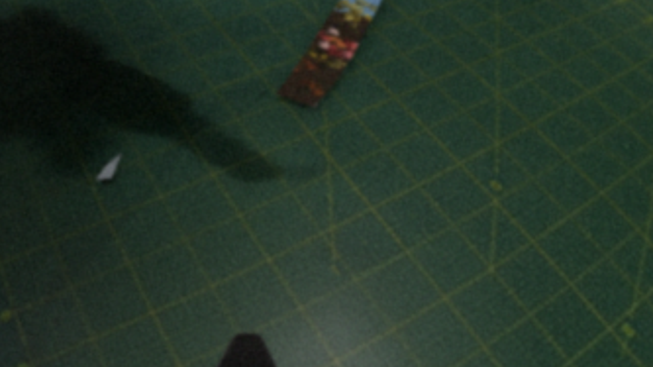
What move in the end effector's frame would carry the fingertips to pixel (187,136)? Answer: 3.1 cm to the left, then 3.9 cm down, then 18.4 cm forward
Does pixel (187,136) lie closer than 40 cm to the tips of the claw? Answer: yes
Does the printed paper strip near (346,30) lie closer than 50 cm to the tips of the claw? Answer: yes
